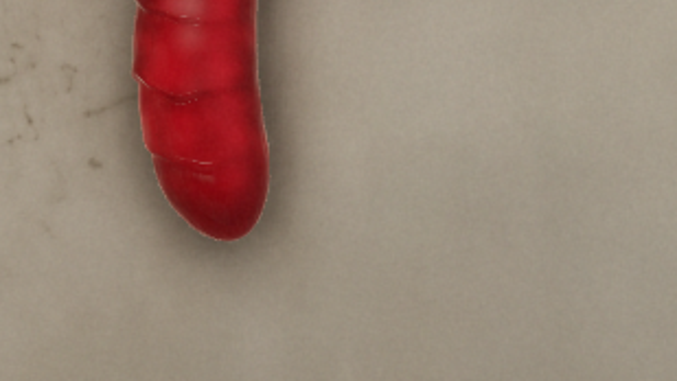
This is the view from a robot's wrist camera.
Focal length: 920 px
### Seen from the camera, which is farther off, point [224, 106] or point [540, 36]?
Point [540, 36] is more distant.

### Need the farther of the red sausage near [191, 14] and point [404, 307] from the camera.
I think point [404, 307].

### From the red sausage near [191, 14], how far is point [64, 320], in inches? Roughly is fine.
Roughly 3 in.

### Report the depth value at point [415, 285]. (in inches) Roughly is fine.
Maybe 9 in.

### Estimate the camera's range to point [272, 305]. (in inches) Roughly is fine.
Its depth is about 9 in.

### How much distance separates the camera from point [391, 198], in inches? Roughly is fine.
I'd estimate 9 in.

